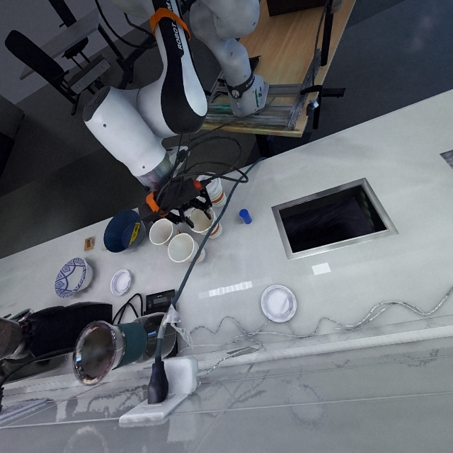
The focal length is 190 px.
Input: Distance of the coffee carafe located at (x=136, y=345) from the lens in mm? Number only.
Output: 440
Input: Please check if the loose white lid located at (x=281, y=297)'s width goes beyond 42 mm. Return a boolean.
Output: true
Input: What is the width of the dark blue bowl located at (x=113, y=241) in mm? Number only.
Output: 175
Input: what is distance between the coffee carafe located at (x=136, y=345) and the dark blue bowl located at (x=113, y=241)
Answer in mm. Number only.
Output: 467
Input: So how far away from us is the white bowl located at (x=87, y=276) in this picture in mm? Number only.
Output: 743
